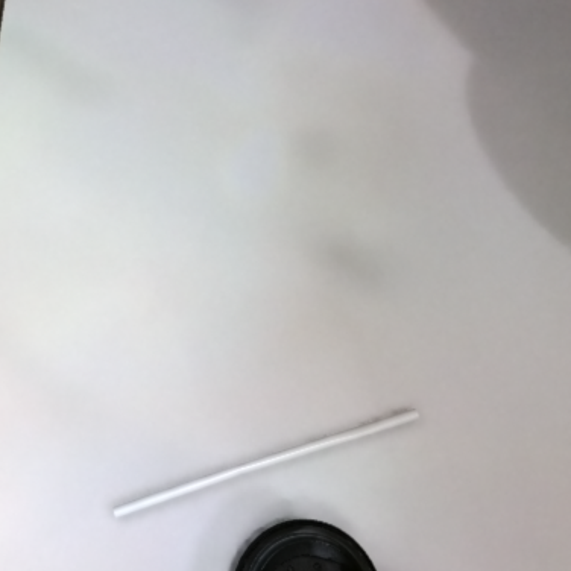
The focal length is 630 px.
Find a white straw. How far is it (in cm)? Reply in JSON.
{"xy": [378, 424], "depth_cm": 42.5}
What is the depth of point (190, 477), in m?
0.43
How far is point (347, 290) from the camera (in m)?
0.46
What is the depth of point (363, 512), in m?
0.42
